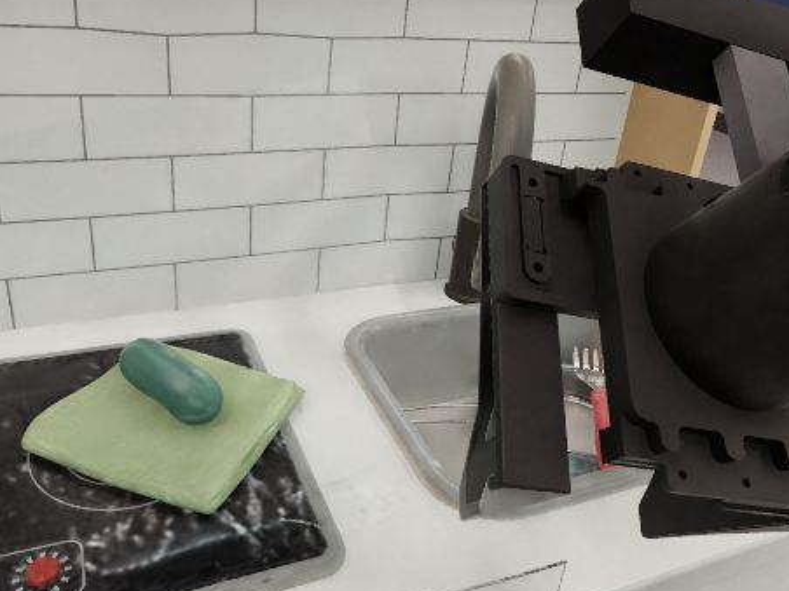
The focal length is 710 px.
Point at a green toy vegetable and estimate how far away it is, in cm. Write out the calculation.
Pixel: (187, 398)
Opposite edges: (156, 400), (188, 359)
Size in the image = sqrt((188 - 156)^2 + (400 - 359)^2) = 52 px
Real size ≈ 2.5 cm
Distance from the camera = focal length * real size / size in the image = 710 * 2.5 / 52 = 34.1 cm
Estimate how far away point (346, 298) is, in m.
0.517
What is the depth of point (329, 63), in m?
0.453
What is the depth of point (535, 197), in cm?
22.4
